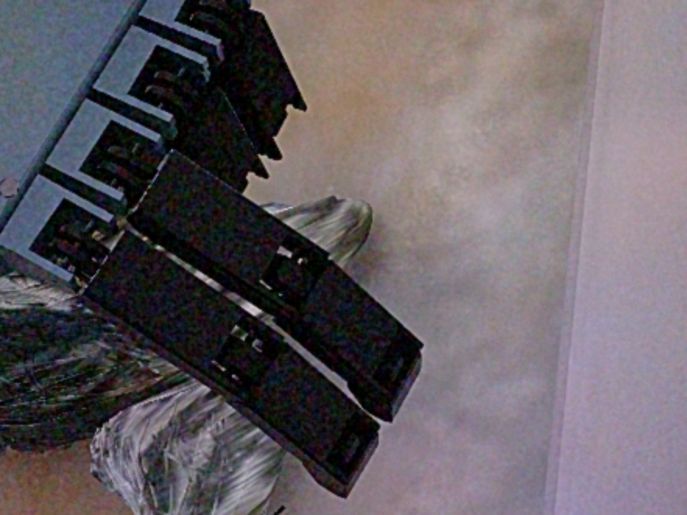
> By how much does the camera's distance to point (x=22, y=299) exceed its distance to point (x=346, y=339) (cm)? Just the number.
16.0
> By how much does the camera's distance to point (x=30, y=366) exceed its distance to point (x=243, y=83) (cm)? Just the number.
16.0
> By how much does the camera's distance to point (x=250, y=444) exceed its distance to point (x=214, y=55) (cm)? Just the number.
14.1
